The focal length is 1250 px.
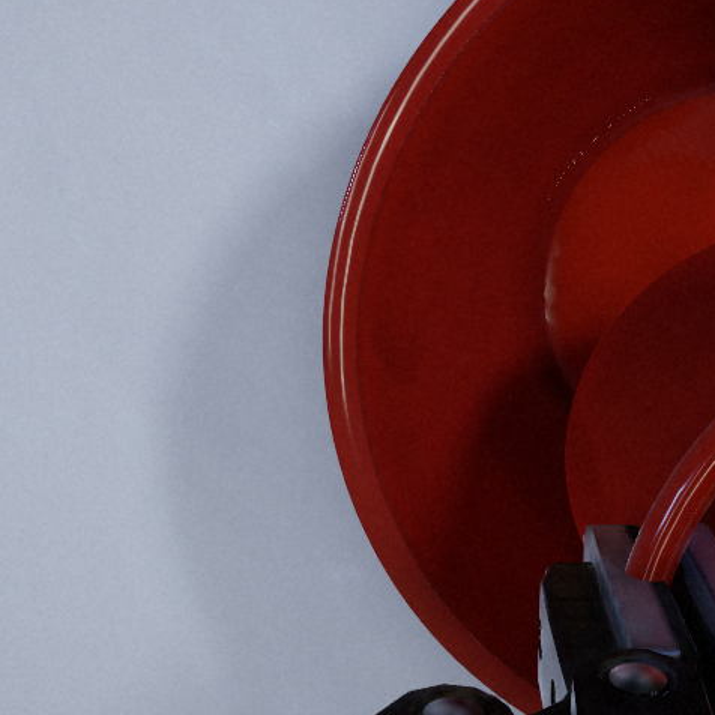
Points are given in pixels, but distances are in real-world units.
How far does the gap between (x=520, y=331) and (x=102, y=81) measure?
9.8cm

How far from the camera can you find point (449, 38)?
0.620 ft

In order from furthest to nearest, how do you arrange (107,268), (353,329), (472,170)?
(107,268) → (472,170) → (353,329)

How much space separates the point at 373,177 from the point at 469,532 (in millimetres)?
73

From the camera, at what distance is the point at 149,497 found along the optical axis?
0.897 ft

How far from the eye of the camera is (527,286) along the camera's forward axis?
0.254 m

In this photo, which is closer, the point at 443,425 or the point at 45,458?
the point at 443,425

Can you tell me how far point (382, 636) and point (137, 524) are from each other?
60mm

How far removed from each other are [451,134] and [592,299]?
5.9 centimetres

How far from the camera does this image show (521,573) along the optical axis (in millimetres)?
238

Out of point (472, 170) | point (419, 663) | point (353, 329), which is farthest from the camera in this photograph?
point (419, 663)

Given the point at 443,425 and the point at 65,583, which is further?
the point at 65,583

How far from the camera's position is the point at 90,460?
27.1 centimetres

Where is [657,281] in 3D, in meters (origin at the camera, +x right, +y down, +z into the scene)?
(0.050, -0.013, 0.206)

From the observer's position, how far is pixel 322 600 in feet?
0.915

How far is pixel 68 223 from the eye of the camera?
0.258 metres

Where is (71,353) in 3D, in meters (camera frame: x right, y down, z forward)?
(-0.060, -0.001, 0.265)

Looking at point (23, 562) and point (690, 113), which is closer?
point (690, 113)

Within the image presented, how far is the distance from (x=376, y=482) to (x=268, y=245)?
0.069m

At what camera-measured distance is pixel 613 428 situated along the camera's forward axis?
0.184 metres

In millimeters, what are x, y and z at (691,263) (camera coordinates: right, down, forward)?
(55, -15, 202)

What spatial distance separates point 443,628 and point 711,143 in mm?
109

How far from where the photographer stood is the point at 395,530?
211mm
